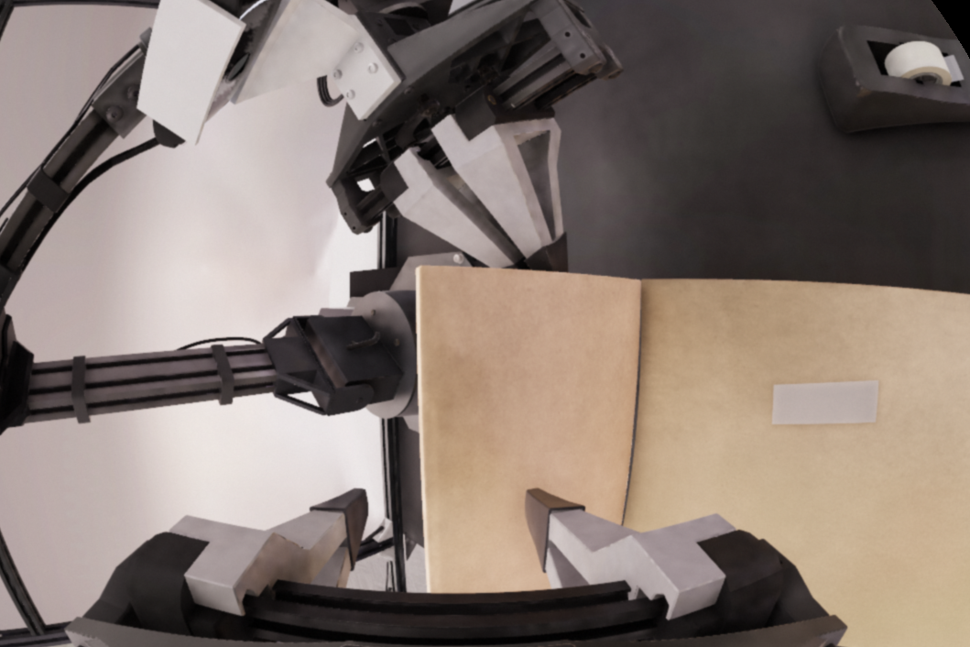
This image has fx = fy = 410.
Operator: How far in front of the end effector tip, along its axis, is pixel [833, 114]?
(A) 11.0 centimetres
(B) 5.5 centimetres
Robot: B
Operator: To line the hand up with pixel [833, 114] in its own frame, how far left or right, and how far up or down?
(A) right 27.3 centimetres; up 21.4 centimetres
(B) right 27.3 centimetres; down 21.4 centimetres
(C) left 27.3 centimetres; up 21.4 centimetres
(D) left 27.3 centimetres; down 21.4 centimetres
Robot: A
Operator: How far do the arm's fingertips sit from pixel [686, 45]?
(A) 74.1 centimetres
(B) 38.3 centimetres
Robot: B
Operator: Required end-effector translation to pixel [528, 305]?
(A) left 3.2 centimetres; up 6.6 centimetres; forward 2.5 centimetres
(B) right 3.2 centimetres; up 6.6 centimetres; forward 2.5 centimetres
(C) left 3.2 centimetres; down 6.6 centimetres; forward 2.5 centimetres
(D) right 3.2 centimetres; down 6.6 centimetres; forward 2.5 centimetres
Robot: B
